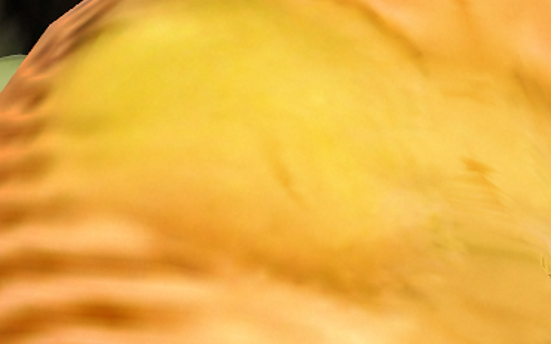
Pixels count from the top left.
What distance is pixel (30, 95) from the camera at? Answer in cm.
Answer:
about 9.3 cm
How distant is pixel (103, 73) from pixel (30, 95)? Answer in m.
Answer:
about 0.008 m
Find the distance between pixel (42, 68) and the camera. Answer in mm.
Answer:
about 95 mm
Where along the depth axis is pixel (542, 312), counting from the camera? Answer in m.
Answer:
about 0.079 m
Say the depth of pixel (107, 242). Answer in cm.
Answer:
about 8.0 cm
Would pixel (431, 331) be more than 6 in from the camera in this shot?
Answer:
no
